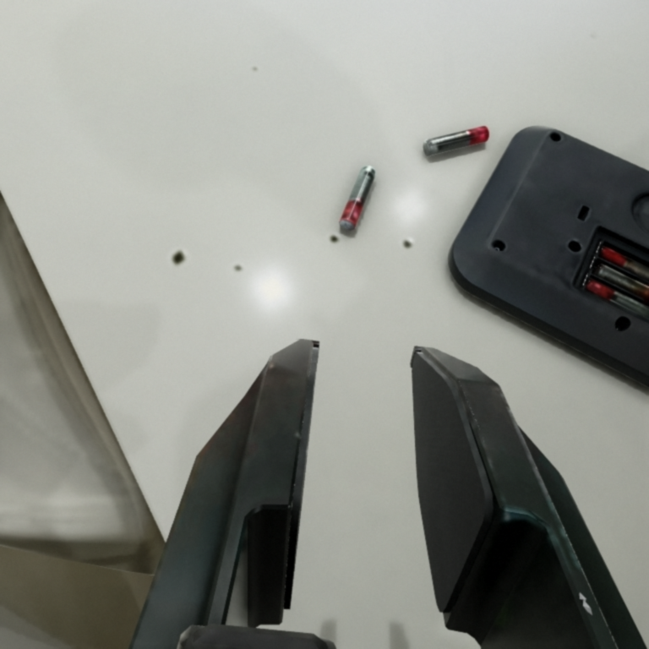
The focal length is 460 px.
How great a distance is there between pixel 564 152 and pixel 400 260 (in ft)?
0.396

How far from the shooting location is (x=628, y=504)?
0.725ft

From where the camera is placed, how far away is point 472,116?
31.4cm

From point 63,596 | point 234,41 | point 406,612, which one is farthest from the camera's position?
point 234,41

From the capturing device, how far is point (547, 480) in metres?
0.068

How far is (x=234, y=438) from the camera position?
0.071 m

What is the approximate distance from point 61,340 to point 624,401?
34.1cm

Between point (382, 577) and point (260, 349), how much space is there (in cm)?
12.2

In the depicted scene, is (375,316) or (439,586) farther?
(375,316)

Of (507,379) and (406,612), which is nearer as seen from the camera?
(406,612)

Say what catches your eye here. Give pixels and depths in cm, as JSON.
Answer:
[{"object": "battery", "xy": [349, 212], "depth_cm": 26.6}]

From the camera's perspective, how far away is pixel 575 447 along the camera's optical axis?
230 mm

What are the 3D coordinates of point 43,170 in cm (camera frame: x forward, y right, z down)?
(27.9, -17.1, -9.4)

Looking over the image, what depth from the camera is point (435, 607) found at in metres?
0.200

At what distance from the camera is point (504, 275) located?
246mm

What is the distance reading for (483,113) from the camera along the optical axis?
31.6 cm

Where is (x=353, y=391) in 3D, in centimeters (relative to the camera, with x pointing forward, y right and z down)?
(23.6, 1.5, 3.5)

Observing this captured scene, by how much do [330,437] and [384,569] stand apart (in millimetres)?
63
